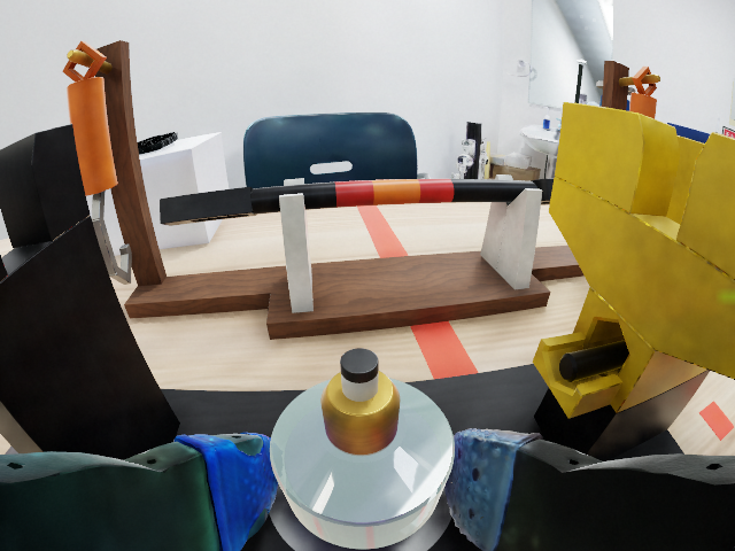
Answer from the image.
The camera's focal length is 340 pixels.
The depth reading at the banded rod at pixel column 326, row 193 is 5.7 inches.
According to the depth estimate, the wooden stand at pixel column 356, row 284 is 6.9 inches from the camera.
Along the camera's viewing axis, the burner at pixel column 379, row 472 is 2.3 inches out.
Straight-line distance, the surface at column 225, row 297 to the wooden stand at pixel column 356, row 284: 2.8 inches.
